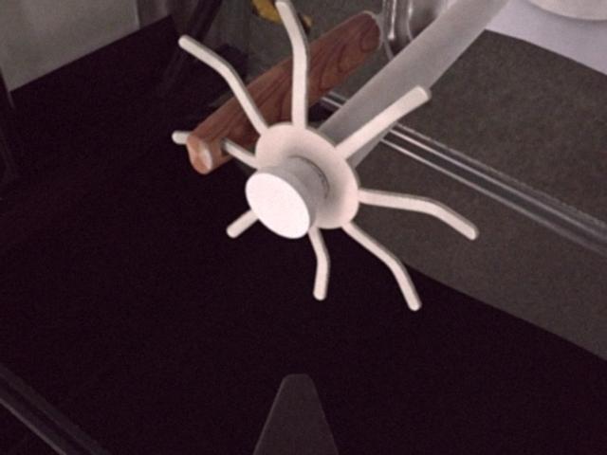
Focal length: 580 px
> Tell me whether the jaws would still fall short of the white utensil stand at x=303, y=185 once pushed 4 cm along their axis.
yes
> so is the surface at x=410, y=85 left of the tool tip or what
no
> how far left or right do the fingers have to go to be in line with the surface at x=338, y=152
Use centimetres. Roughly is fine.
It's 1 cm right.
